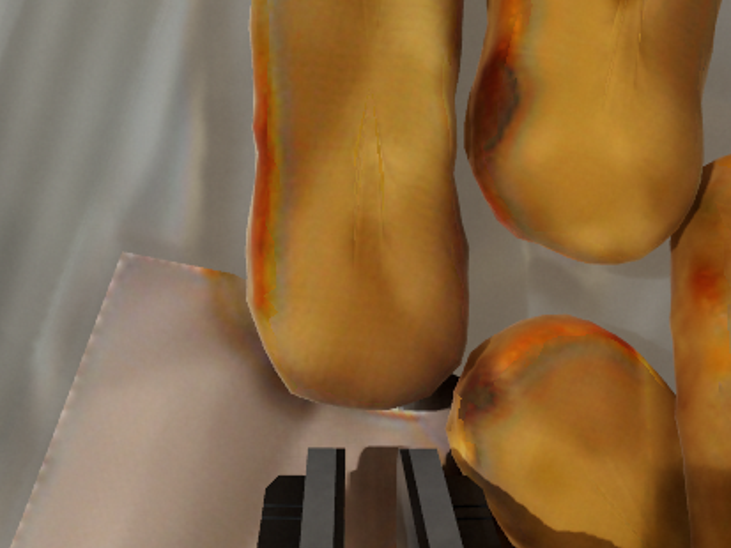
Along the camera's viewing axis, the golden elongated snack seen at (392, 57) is twenty-one centimetres out.
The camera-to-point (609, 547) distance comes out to twenty-two centimetres.
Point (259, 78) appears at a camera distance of twenty-one centimetres.
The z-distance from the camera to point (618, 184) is twenty-one centimetres.
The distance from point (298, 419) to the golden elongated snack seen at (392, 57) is seven centimetres.
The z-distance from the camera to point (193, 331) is twenty-three centimetres.
